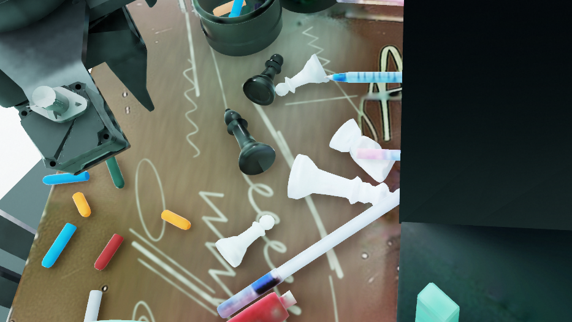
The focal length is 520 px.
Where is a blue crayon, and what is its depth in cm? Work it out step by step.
Position in the image: (61, 244)
Edges: (45, 266), (72, 224)
Size in the image = sqrt((72 - 45)^2 + (266 - 224)^2) = 50 px
Actual size: about 3.0 cm
Distance from the camera = focal length * actual size / size in the image = 520 * 3.0 / 50 = 31.2 cm
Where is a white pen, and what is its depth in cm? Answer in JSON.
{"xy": [320, 249], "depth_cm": 30.6}
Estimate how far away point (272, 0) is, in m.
0.365
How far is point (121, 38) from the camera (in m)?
0.245
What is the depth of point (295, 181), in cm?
31.4
